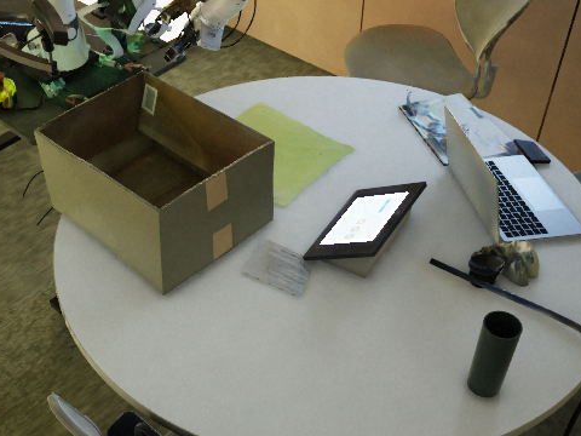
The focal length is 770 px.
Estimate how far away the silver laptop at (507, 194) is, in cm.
188.3
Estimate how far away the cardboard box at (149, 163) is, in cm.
192.7
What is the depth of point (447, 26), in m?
3.15
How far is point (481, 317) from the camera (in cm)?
169.7
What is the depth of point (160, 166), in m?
2.13
